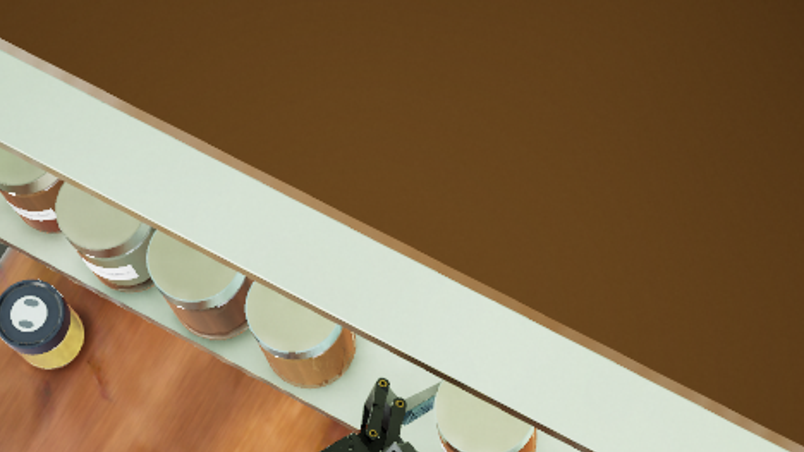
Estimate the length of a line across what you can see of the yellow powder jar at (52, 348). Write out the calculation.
True span ≈ 8.0 cm
Opposite edges: (35, 365), (82, 322)
Span in pixels = √((82 - 35)² + (365 - 322)²) = 64 px
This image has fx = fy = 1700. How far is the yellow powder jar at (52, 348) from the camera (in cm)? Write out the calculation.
Distance from the camera = focal length × true span / span in pixels = 1700 × 8.0 / 64 = 212.5 cm
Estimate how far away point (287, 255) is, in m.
1.12
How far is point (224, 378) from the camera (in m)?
2.15
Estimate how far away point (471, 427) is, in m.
1.24
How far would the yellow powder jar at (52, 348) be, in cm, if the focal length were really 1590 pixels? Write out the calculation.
Distance from the camera = focal length × true span / span in pixels = 1590 × 8.0 / 64 = 198.8 cm
